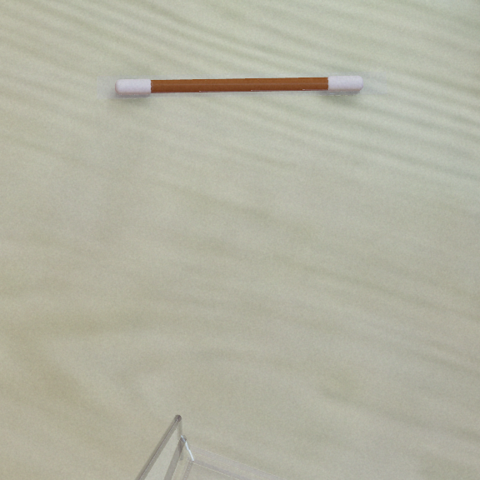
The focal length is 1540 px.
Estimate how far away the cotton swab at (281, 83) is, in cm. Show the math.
Physical size ≈ 9.8 cm
Endpoints: (96, 87), (386, 82)
Size in the image = √((386 - 96)² + (87 - 82)²) = 290 px
Distance from the camera = focal length × physical size / size in the image = 1540 × 9.8 / 290 = 52.0 cm
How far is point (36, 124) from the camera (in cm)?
51.7
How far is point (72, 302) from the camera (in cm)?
49.8
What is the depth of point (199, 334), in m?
0.50
